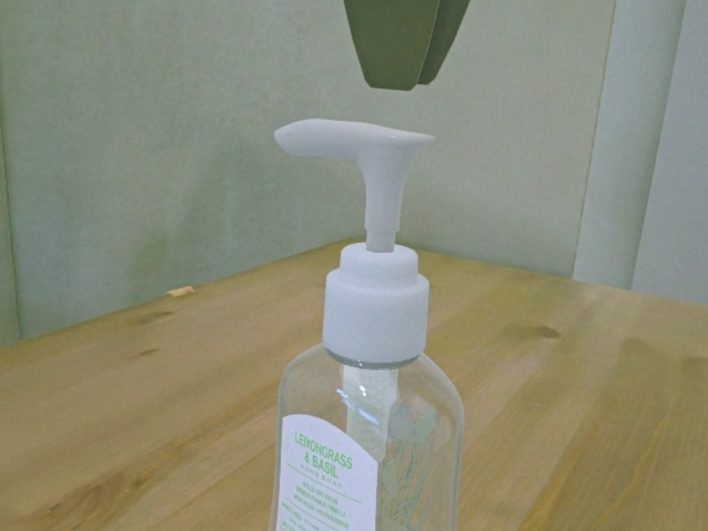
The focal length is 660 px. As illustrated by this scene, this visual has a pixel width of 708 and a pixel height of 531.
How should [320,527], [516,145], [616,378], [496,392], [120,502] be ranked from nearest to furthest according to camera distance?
[320,527]
[120,502]
[496,392]
[616,378]
[516,145]

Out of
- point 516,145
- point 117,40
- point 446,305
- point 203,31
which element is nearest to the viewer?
point 446,305

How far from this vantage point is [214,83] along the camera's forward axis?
0.962 metres

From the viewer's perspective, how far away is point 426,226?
84.9 cm

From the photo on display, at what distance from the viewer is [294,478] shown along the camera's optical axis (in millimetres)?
180

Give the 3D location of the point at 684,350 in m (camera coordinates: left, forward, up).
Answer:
(-0.275, 0.543, -0.071)

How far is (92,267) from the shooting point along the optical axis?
1163 millimetres

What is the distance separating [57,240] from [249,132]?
468mm

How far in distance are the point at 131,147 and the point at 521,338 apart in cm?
75.1

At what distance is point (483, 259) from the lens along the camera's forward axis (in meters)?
0.822

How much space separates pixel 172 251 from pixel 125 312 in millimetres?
521

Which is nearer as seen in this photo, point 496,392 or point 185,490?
point 185,490

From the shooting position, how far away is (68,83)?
109.9 cm

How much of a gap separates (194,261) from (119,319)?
514 mm

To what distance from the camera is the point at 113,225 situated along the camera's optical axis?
3.668 feet

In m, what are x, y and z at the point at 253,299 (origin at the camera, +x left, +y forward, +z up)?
(0.091, 0.608, -0.032)

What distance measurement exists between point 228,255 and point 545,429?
2.287 feet

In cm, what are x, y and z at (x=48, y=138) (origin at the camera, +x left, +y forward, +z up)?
(51.6, 114.7, 21.5)

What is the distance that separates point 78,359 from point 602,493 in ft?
1.141

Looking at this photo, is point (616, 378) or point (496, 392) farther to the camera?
point (616, 378)

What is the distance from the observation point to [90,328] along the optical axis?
0.520 meters

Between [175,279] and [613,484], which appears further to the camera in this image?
[175,279]

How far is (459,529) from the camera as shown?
0.305m
